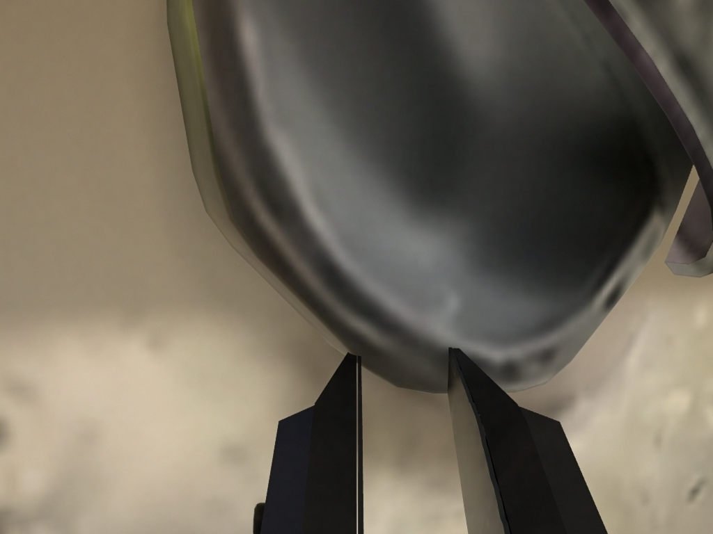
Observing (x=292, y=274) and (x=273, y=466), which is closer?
(x=273, y=466)

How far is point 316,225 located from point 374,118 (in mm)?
20

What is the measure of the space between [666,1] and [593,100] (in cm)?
3.7

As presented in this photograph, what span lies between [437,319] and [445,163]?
2.8 cm

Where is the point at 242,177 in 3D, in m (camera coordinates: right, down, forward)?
(-0.018, -0.014, 0.117)

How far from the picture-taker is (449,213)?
0.436 feet

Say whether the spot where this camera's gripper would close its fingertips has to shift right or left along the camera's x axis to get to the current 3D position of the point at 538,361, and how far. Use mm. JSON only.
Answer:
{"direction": "right", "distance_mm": 27}

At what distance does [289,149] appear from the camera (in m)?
0.119

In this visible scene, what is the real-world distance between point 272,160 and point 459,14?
42 millimetres

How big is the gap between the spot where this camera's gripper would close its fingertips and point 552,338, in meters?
0.030

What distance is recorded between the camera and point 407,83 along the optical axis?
12.6cm

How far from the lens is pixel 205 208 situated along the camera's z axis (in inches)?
5.32

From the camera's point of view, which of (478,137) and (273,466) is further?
(478,137)

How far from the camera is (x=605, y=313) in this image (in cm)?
15.1

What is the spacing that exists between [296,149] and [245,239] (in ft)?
0.055

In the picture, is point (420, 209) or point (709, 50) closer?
point (709, 50)

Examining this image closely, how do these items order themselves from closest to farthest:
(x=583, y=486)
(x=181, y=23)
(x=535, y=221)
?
1. (x=583, y=486)
2. (x=181, y=23)
3. (x=535, y=221)

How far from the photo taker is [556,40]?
0.137 m

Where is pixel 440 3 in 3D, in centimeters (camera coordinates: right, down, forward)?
(1.4, -4.5, 12.6)

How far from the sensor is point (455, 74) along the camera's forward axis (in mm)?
129

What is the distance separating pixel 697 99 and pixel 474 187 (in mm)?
39

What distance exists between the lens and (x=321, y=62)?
0.119 meters

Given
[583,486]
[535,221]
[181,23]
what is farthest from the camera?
[535,221]

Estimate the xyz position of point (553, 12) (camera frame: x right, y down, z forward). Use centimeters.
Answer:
(3.6, -4.6, 13.6)

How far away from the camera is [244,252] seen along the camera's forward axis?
13.1 centimetres

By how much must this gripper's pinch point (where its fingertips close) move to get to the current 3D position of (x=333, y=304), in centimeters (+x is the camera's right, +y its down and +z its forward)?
(-1.3, -1.1, -1.5)
